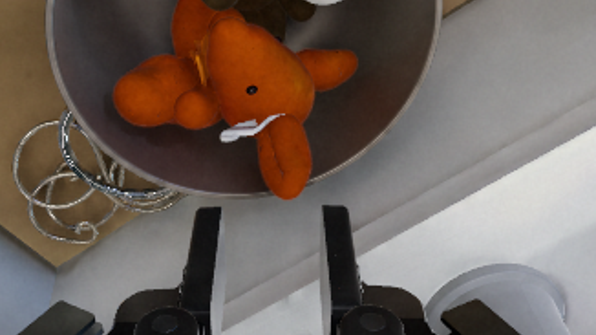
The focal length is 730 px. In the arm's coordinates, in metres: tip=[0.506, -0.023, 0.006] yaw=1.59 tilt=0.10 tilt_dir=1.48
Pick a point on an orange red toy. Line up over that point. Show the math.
Orange red toy: at (229, 46)
Where the gripper would land: (253, 111)
Offset right in the picture ≈ -0.007 m
Offset up in the picture ≈ 0.022 m
Picture right, in the arm's axes = (cos(yaw), sin(yaw)) = (cos(1.59), sin(1.59)) = (-0.019, 1.000)
Picture up, in the arm's axes = (-sin(yaw), cos(yaw)) = (-1.000, -0.019)
Move = offset right · picture right + offset up · picture up = -0.007 · (-0.019, 1.000) + 0.022 · (-1.000, -0.019) = (-0.022, -0.007) m
Goal = tip + move = (0.506, -0.023) + (-0.022, -0.007) = (0.484, -0.030) m
Length of the move = √((-0.022)² + (-0.007)²) = 0.023 m
Lined up before moving (within 0.02 m)? 0.023 ≥ 0.02, so no
